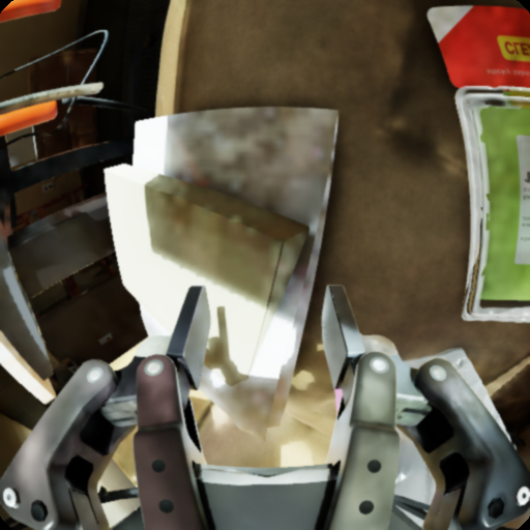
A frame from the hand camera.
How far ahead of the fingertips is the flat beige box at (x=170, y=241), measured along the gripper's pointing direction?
approximately 75 mm
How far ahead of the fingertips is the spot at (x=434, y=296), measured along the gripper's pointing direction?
approximately 14 mm
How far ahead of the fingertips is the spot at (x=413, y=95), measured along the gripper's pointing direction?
approximately 47 mm
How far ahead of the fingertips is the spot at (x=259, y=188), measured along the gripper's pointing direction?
approximately 61 mm
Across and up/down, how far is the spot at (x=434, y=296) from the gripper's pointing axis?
102 mm to the right, 14 mm down
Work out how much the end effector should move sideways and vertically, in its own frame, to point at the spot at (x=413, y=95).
80 mm to the right, 97 mm up
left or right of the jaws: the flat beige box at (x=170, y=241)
left
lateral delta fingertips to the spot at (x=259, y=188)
4 mm to the left
